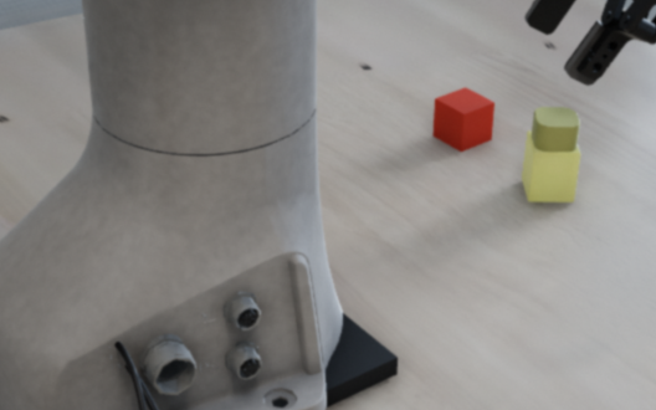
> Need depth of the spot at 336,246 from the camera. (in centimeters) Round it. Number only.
80
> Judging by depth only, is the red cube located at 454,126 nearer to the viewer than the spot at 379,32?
yes
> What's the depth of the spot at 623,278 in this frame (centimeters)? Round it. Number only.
77
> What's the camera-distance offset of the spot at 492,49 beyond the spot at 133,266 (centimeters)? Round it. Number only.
45
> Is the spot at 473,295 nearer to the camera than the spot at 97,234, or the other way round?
spot at 97,234
